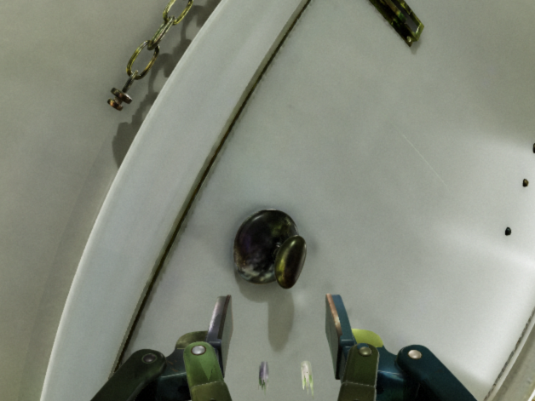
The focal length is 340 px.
1. The door chain: how do the jaws need to move on all three axes to get there, in inches? A rough figure will do.
2 inches to the left, then 6 inches up, then 2 inches forward.
2. For the next grasp on the point at (486,38), shift left or shift right?
Right.
3. In the direction the gripper is pointing, how far off is the point at (486,38), in inches? A rough figure will do.
Roughly 9 inches.
